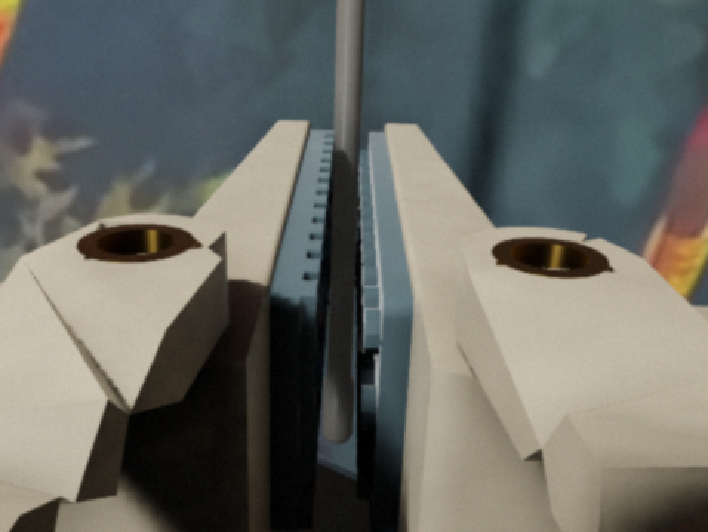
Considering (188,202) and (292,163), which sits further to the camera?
(188,202)

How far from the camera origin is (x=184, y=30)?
0.13 metres

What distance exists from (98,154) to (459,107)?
60 millimetres

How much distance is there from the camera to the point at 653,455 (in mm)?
26

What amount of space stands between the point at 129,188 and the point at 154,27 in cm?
2.7

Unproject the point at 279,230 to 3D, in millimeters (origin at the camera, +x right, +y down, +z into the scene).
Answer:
(-6, -3, 61)

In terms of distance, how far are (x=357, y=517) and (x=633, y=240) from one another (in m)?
0.07

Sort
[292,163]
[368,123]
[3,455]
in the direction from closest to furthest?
[3,455], [292,163], [368,123]

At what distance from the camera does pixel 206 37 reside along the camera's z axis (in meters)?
0.13

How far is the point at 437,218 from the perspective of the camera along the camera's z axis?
65 millimetres

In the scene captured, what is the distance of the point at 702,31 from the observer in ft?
0.41

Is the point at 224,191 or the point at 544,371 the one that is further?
the point at 224,191

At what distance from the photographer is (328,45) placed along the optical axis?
128 mm

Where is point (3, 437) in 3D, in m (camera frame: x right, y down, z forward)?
(-0.011, 0.006, 0.026)

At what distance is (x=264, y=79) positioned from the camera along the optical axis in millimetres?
130

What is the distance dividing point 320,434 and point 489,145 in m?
0.06

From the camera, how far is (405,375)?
0.05 meters

